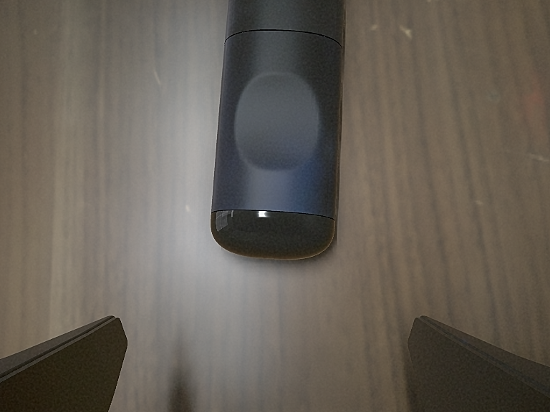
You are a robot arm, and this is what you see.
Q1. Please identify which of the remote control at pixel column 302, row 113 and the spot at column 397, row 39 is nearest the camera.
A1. Going with the remote control at pixel column 302, row 113.

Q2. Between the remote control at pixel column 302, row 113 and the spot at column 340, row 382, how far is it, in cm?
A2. Somewhere around 9.0 cm.

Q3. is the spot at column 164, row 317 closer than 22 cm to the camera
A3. yes

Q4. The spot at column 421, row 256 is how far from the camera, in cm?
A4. Looks like 16.3 cm.

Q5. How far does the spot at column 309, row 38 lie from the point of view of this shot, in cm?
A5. The depth is 15.4 cm.

